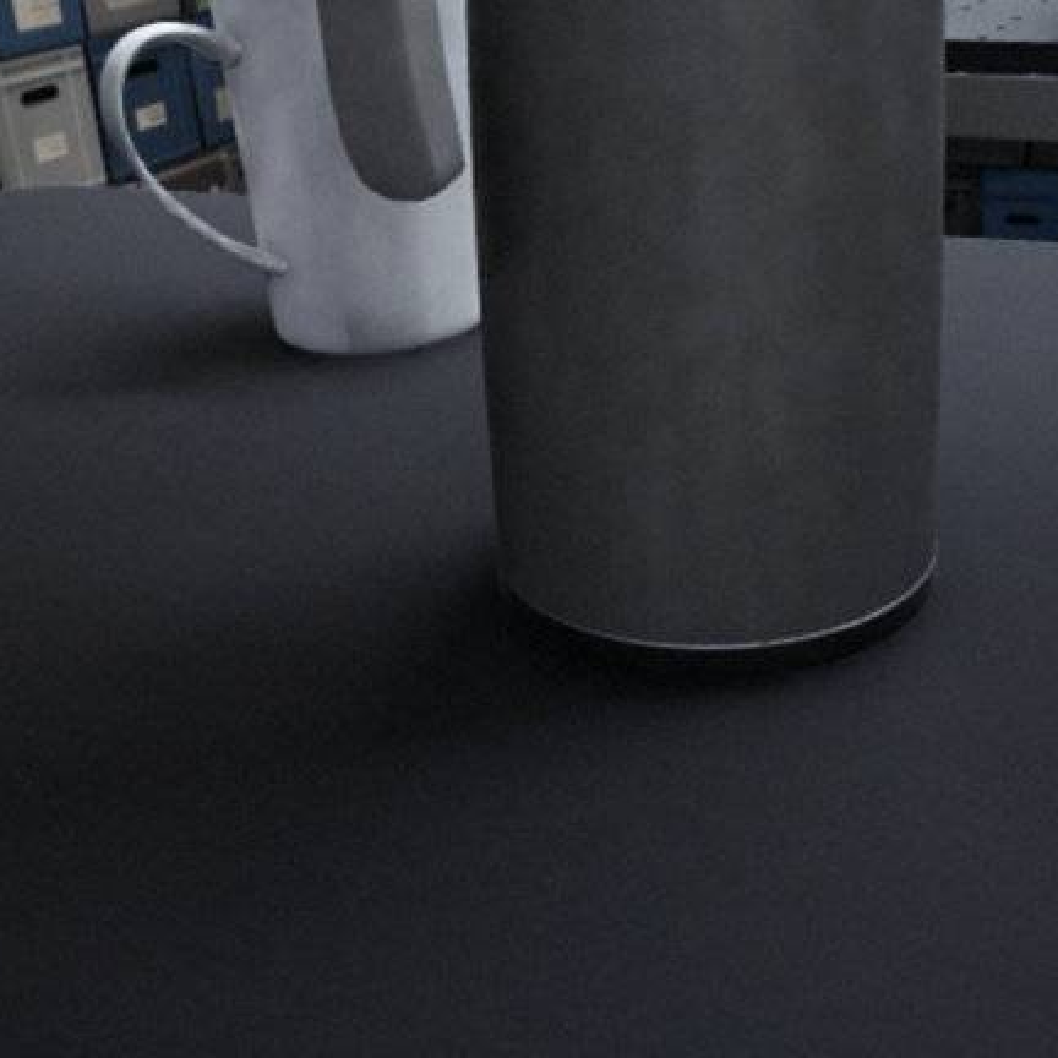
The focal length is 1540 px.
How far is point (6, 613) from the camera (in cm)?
34.4
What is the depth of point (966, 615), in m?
0.32
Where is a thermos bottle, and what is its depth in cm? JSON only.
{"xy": [660, 165], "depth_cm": 26.4}
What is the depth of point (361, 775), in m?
0.28
